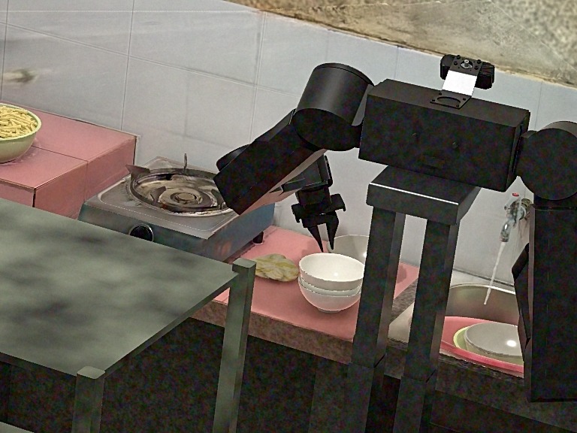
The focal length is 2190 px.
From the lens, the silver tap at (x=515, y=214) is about 4.30 m away.
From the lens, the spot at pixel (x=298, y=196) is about 4.35 m away.
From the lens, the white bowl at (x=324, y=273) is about 4.31 m away.
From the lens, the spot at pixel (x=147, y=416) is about 4.93 m away.
